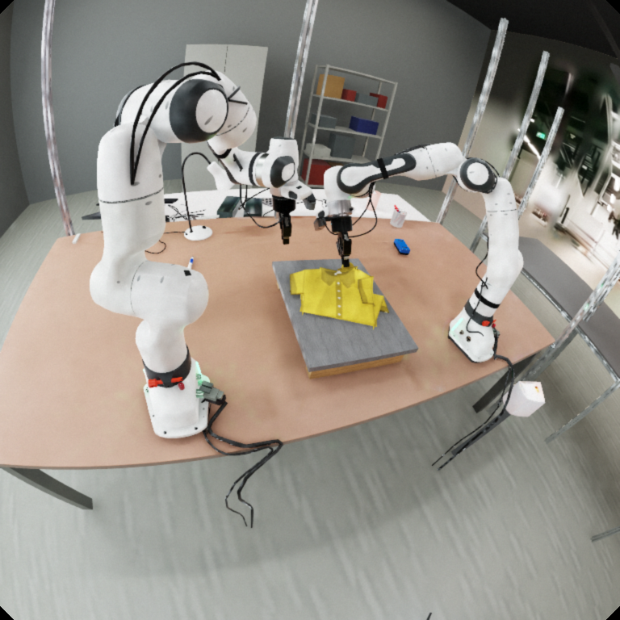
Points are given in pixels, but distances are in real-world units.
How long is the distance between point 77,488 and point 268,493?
3.216 ft

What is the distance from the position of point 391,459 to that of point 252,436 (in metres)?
1.040

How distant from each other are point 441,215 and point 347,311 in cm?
148.2

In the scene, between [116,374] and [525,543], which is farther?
[525,543]

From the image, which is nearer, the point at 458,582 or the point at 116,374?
the point at 116,374

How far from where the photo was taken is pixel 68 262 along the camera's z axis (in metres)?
1.028

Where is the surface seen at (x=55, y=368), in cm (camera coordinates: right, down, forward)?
(-80.0, 18.4, 67.3)

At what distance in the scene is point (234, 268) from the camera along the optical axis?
1166mm

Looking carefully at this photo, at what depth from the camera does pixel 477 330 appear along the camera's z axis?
3.167ft

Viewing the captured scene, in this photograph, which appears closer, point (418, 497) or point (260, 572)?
point (260, 572)

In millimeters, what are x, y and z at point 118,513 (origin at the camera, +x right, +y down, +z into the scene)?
(-889, 946, 934)

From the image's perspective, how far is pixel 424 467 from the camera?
1.378 metres

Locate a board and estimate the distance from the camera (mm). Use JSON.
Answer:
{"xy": [337, 349], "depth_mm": 823}

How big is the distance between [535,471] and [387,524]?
1151mm

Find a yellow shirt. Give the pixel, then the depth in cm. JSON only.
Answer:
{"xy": [345, 303], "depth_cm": 95.2}

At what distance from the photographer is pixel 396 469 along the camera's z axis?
4.467 ft

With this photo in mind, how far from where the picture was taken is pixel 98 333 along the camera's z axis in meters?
0.808

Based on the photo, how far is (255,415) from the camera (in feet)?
2.395

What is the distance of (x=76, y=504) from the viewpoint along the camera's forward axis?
80.2 centimetres
